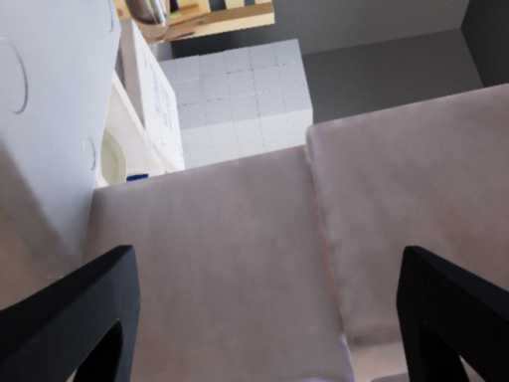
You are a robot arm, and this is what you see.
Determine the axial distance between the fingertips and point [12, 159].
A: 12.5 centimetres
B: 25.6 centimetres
A
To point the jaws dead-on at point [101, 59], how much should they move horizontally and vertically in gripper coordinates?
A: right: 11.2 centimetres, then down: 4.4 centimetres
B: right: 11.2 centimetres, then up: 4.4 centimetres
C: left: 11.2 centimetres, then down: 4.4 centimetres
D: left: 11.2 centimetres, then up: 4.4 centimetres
C
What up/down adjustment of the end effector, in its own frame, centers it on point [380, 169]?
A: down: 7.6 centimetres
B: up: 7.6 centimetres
A
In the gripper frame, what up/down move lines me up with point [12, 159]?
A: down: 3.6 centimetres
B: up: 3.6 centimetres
A
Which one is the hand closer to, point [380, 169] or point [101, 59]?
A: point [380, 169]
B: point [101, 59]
A
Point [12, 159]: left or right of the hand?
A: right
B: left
B
